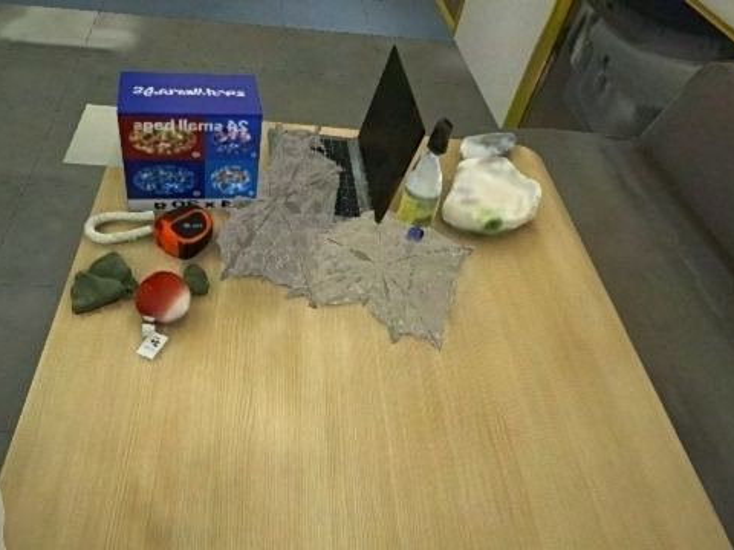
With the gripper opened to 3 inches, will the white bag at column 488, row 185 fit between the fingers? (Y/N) N
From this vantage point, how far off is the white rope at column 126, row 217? approx. 40.6 inches
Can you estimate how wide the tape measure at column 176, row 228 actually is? approx. 3.9 inches
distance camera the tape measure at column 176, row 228 approx. 38.8 inches
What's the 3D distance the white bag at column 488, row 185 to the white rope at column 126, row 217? approx. 26.2 inches
